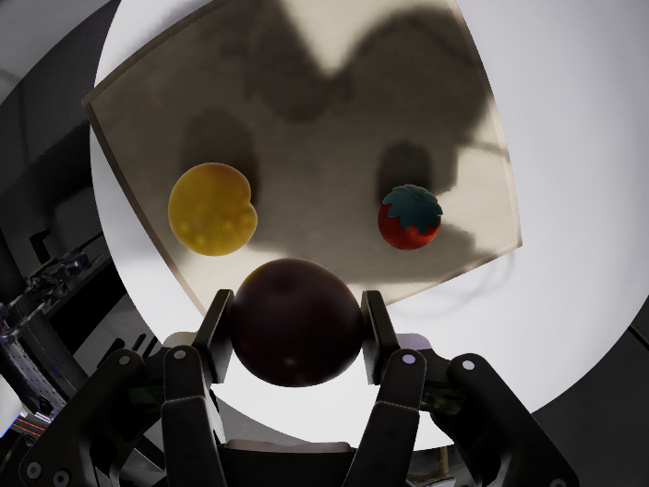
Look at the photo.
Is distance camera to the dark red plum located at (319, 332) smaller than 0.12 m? yes
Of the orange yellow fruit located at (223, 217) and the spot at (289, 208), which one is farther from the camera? the spot at (289, 208)
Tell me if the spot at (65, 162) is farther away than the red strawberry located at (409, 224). yes
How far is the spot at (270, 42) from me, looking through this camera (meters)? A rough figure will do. approximately 0.16 m
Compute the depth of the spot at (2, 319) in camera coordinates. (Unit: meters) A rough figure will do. approximately 0.19 m
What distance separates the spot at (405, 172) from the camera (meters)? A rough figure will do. approximately 0.20 m
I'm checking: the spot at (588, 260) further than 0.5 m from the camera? no
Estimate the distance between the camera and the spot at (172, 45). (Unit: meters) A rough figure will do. approximately 0.16 m
